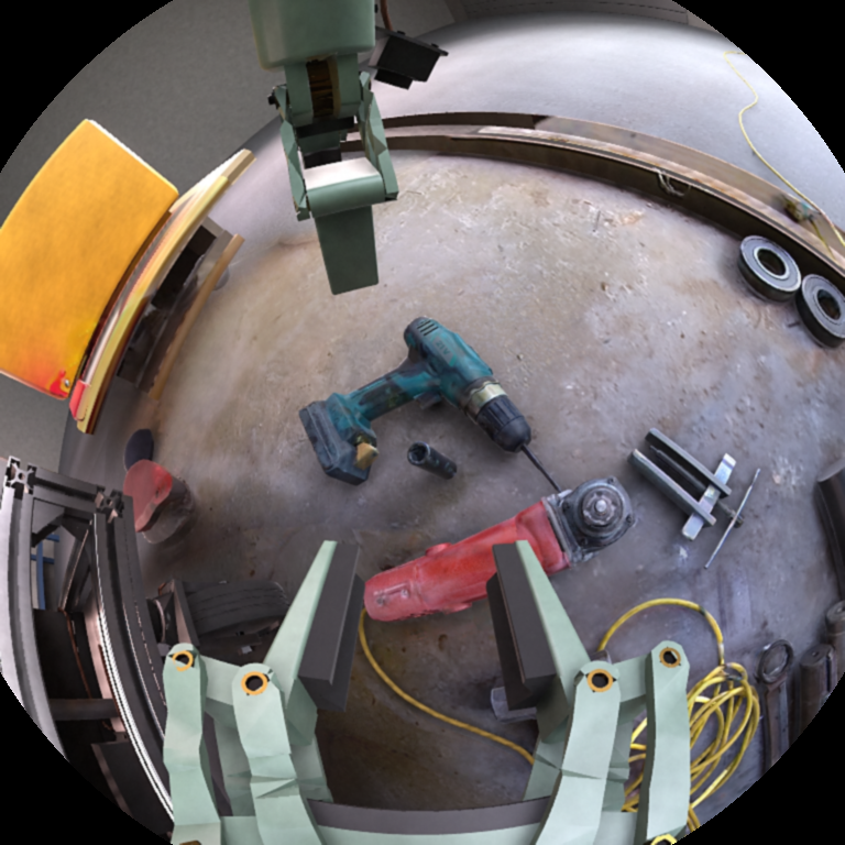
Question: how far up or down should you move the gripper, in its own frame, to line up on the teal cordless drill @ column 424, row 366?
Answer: Up 0.6 in.

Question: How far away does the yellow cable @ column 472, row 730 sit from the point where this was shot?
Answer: 9.6 in.

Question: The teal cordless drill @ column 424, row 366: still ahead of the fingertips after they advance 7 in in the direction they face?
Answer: Yes.

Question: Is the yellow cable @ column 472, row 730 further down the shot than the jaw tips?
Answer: Yes.

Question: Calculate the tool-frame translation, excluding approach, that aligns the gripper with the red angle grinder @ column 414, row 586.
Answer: Left 0.3 in / down 5.8 in.

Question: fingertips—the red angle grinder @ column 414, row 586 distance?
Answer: 7.5 in.

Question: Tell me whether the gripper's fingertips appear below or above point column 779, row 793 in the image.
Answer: Above.

